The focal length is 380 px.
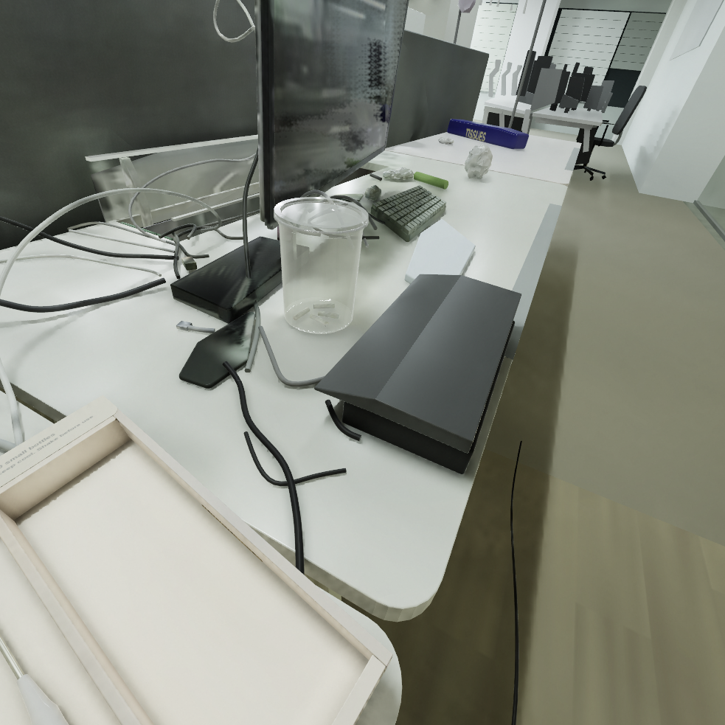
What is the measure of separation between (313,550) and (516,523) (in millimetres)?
1018

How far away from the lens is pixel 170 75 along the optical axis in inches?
29.33

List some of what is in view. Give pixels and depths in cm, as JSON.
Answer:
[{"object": "clear container", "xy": [331, 273], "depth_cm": 43.5}, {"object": "dark grey box", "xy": [408, 362], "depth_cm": 37.1}, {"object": "keyboard", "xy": [400, 218], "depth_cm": 83.7}]

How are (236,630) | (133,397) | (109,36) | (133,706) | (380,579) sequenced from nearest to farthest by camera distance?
1. (133,706)
2. (236,630)
3. (380,579)
4. (133,397)
5. (109,36)

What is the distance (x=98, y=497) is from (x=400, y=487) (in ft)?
0.75

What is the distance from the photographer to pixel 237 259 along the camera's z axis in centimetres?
58.8

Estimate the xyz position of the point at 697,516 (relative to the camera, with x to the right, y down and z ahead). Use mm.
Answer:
(1036, 478, 1188)

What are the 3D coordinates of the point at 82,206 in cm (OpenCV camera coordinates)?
(-50.8, -28.2, 68.8)

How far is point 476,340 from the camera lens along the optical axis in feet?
1.37

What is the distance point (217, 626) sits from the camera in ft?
0.71

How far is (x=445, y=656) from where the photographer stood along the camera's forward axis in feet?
2.73

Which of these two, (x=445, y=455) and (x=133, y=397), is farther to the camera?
(x=133, y=397)

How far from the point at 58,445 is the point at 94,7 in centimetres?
73.2

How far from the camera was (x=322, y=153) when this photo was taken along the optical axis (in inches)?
25.06

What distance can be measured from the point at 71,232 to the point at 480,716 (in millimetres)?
1202

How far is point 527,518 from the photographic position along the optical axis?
1.12m

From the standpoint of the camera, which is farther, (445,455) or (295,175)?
(295,175)

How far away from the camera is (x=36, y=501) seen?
0.26 meters
